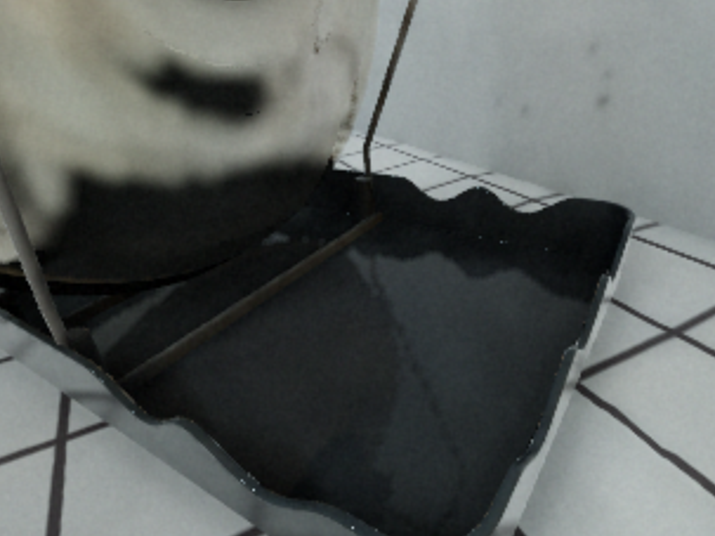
distance from camera to point 317,466, in meters?

0.093 m

what is distance of point 189,147 to the camera
In meters, please.

0.123 m

distance camera the black rack at 392,357
In meters, please.

0.123 m

